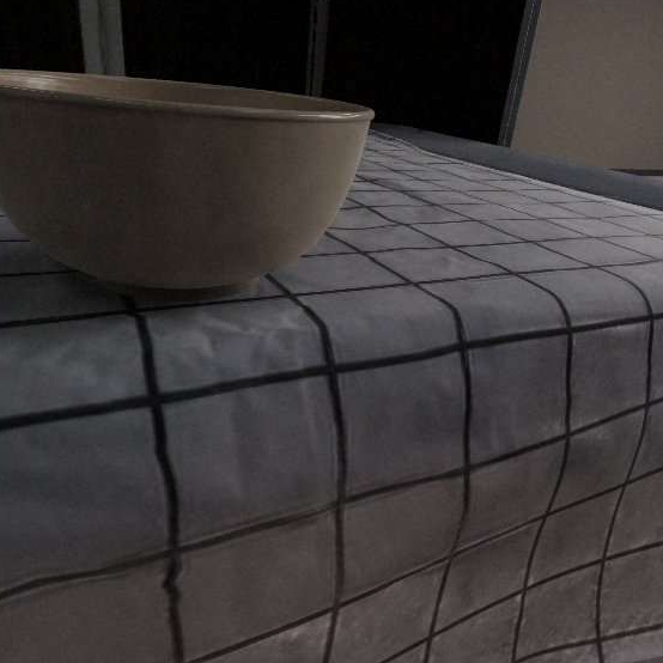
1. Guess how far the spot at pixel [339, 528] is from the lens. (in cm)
~16.2 cm
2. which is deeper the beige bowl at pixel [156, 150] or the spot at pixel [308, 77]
The spot at pixel [308, 77]
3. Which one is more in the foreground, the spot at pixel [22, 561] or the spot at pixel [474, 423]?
The spot at pixel [22, 561]
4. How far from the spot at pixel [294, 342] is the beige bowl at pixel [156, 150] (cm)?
~5.8 cm
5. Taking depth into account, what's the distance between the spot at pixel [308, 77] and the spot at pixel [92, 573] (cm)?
~110.4 cm
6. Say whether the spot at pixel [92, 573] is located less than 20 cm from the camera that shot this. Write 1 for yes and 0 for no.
1
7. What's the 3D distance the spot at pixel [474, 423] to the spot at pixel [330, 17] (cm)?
~108.6 cm
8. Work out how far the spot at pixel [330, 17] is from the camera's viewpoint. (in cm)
~106.4 cm
